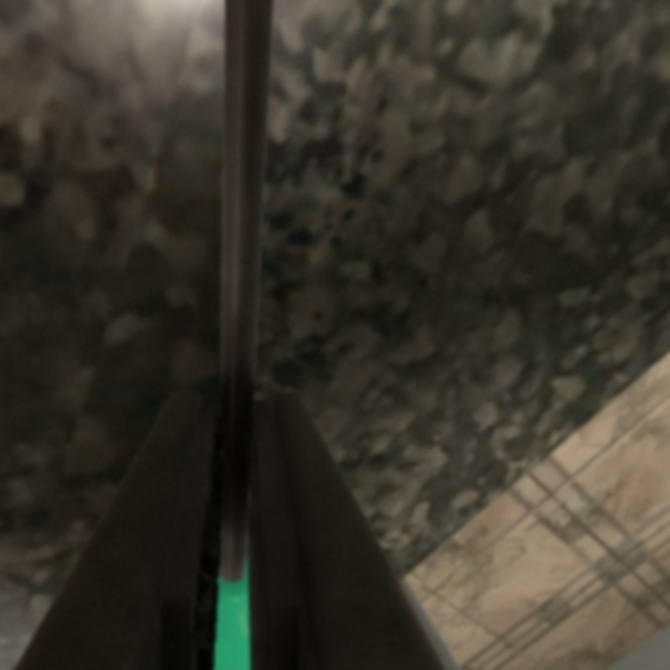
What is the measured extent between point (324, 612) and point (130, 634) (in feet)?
0.038

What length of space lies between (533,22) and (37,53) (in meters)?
0.117

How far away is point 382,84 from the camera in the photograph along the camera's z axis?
0.578 ft

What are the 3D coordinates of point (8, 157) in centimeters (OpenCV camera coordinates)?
(-7.7, -4.1, 15.0)

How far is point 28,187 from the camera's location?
6.04 inches

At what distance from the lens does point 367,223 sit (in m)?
0.187

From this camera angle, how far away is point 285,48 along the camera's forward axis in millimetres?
165

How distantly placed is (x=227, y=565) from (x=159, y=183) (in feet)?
0.345

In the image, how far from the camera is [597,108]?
199 millimetres

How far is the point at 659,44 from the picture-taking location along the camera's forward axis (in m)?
0.198

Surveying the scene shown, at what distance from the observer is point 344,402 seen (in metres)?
0.205

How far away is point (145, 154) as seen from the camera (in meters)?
0.161

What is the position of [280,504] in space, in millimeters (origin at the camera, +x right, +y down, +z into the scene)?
(-5, 15, 53)

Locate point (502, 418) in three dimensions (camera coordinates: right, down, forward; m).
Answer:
(0.054, 0.031, 0.229)

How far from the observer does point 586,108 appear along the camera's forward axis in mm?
198
